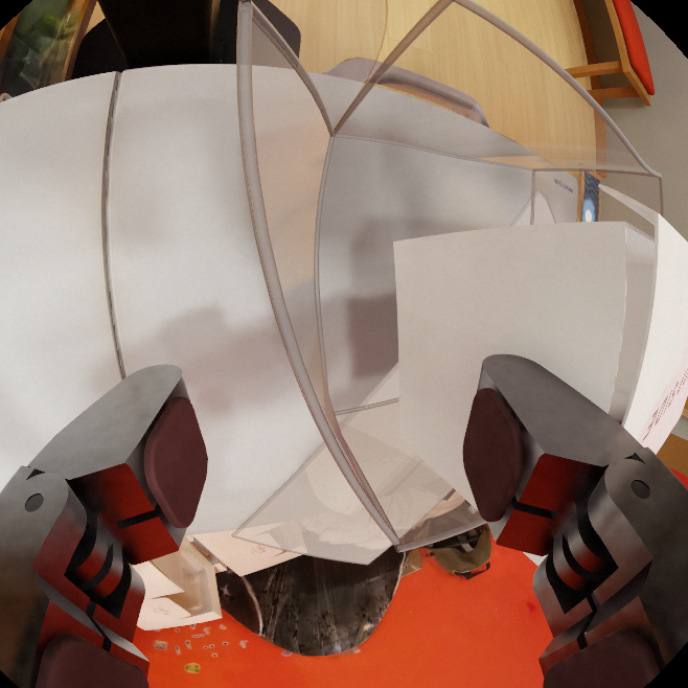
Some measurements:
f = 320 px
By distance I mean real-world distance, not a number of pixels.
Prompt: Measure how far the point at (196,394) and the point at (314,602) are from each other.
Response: 908 millimeters

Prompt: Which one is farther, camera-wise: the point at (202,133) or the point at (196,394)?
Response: the point at (196,394)

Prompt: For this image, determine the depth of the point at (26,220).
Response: 136 millimeters

